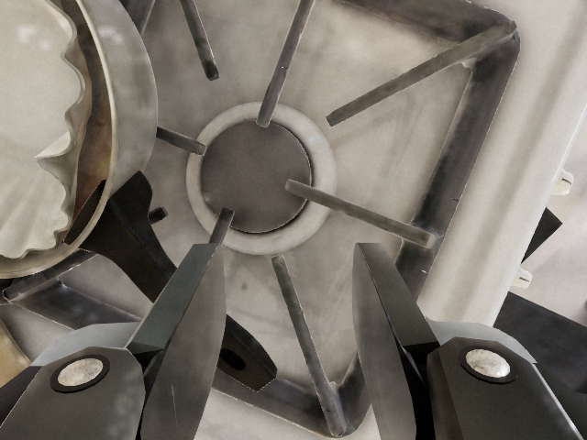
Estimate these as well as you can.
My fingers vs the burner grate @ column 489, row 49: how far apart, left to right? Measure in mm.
Roughly 107mm right.
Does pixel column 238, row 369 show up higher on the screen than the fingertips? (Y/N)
N.
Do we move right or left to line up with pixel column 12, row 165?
For pixel column 12, row 165, it's left.
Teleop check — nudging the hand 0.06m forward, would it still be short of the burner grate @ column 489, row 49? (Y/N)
Y
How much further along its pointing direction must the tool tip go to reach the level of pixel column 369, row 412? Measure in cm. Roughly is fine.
Close to 11cm.
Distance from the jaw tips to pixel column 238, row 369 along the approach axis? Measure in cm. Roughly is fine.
7cm from the fingertips.
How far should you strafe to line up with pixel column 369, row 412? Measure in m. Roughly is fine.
0.05m right, approximately.
